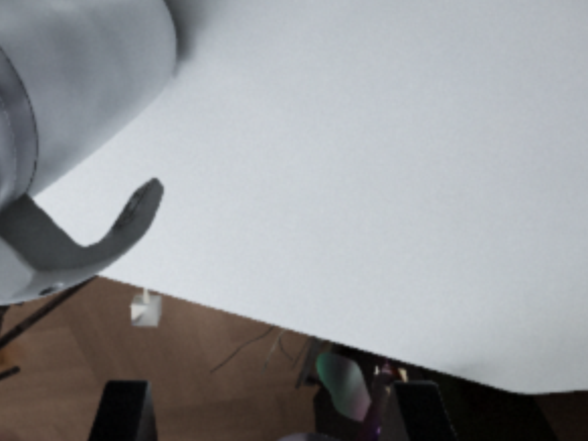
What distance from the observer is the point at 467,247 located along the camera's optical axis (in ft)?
1.280

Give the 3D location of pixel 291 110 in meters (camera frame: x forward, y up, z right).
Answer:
(0.337, 0.075, -0.003)

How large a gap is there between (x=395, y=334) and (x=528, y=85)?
0.215 meters

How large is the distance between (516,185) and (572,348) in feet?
0.562

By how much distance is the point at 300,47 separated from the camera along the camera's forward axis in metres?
0.320

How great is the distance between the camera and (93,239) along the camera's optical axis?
37.5 centimetres

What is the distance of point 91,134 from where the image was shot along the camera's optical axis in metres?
0.186

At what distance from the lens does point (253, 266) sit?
0.391m

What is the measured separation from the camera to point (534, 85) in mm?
338

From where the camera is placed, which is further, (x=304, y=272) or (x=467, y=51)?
(x=304, y=272)

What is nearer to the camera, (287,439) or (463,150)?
(463,150)

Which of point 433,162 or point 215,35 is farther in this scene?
point 433,162

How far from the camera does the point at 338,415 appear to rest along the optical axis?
1.260 m

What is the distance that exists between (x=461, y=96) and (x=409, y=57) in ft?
0.147

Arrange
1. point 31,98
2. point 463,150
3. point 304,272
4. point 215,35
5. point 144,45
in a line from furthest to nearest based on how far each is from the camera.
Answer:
point 304,272, point 463,150, point 215,35, point 144,45, point 31,98

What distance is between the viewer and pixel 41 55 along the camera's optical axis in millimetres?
147

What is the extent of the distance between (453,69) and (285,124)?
11.3 cm

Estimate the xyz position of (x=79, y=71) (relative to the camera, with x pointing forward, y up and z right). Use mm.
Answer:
(168, 52, -76)

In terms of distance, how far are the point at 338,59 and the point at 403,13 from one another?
46 mm

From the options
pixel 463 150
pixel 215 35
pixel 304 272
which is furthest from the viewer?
pixel 304 272

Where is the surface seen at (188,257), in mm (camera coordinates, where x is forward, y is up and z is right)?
(385, -30, -85)

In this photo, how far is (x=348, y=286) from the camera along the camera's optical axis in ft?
1.319

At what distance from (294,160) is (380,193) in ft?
0.226
